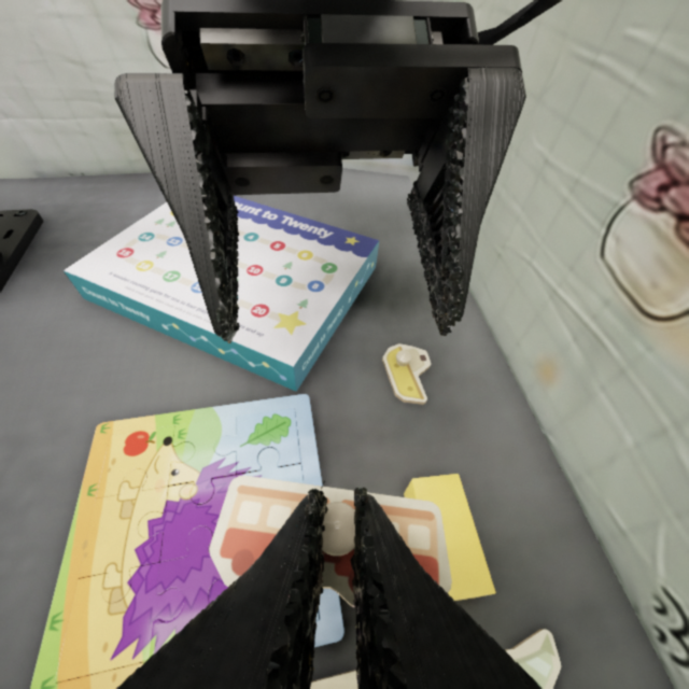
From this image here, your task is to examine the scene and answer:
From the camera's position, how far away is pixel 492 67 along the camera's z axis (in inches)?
4.40

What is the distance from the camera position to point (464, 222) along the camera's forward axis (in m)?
0.12

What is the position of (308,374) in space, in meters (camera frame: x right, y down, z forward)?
(-0.028, 0.023, 0.280)

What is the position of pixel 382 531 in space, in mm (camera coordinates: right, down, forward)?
(7, 36, 68)

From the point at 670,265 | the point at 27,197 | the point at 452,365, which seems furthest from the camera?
the point at 27,197

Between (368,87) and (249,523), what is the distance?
5.40 inches

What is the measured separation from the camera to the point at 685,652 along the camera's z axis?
0.17 meters

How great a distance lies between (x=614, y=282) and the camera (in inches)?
7.64

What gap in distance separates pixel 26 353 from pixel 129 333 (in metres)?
0.07

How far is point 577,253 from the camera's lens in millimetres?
217

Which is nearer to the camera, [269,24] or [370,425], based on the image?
[269,24]

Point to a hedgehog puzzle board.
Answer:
(304, 411)

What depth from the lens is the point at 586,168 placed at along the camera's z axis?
20.7cm

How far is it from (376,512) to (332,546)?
0.02m

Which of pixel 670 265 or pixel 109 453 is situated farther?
pixel 109 453

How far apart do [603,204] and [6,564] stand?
1.255 ft

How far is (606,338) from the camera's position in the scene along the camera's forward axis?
20.1 cm

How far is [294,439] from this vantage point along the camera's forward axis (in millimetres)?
240
